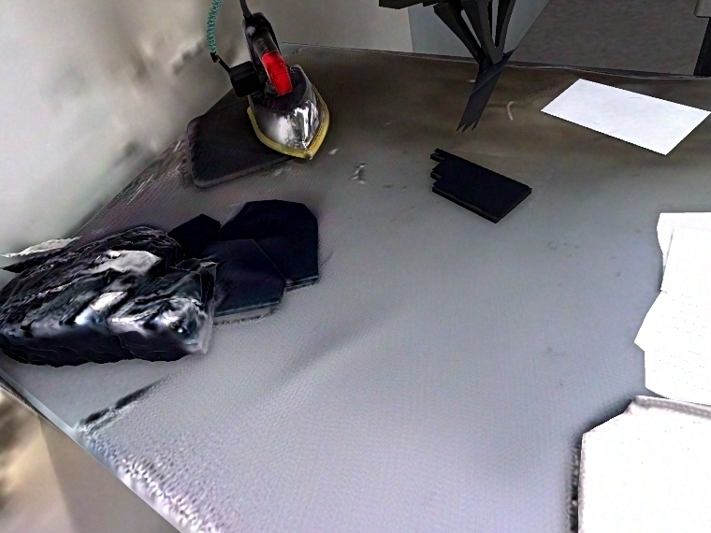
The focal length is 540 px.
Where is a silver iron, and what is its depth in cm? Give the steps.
Pixel: (292, 111)
Endpoints: (249, 105), (302, 70)
Size in the image = sqrt((302 - 249)^2 + (105 - 70)^2) = 64 px
Actual size ≈ 9.6 cm
Depth = focal length * actual size / size in the image = 540 * 9.6 / 64 = 81.0 cm
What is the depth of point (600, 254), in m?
0.535
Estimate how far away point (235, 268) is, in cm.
64.4
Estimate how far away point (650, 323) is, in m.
0.473
